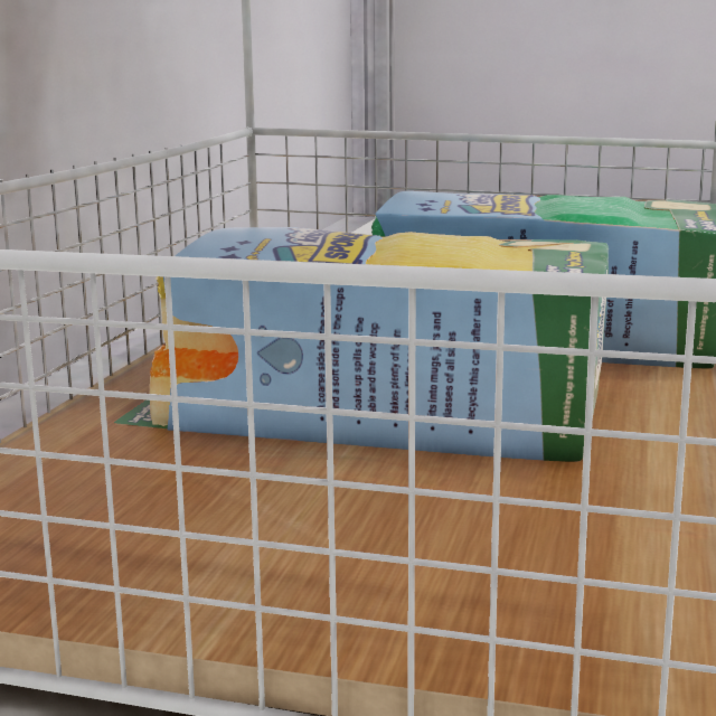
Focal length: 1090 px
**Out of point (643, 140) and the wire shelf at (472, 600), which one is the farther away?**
Point (643, 140).

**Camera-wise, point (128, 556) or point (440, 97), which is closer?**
Point (128, 556).

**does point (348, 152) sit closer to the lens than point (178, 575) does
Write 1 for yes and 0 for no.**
0

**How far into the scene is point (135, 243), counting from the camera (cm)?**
52.8 cm.

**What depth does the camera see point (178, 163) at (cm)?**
57.0 cm.

